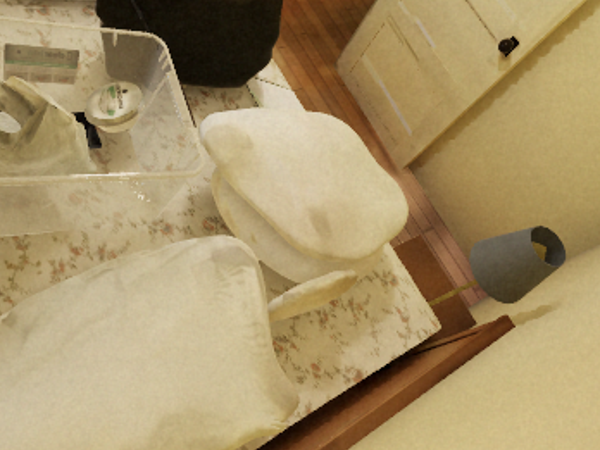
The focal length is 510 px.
| shallower of the crumpled bag at (x=31, y=140) and the black tote bag at (x=228, y=18) | the crumpled bag |
| the white pillow at (x=43, y=388) vs the lamp at (x=540, y=252) closest | the white pillow |
| the spot at pixel (x=430, y=30) distance from lens | 242cm |
| further back: the spot at pixel (x=583, y=437) or the spot at pixel (x=504, y=361) | the spot at pixel (x=504, y=361) |
